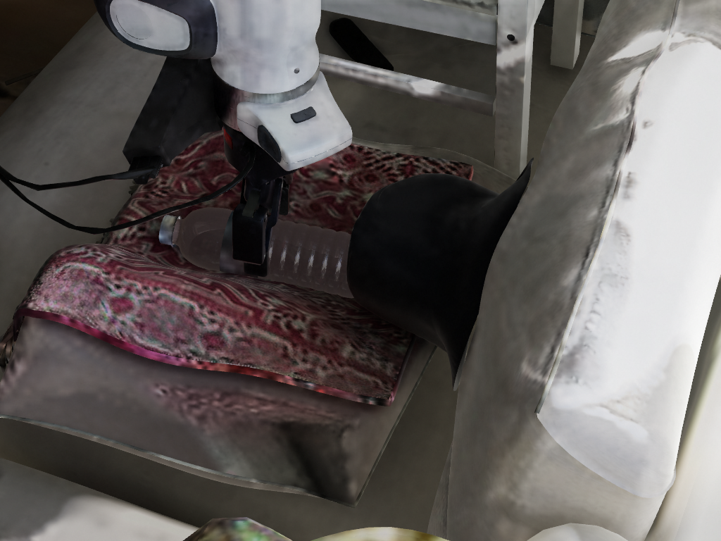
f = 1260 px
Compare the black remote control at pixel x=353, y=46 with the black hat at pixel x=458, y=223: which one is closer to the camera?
the black hat

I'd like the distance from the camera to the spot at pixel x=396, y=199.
1107 mm

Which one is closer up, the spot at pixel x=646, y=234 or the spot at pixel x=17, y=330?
the spot at pixel x=646, y=234

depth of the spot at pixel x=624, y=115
987 mm

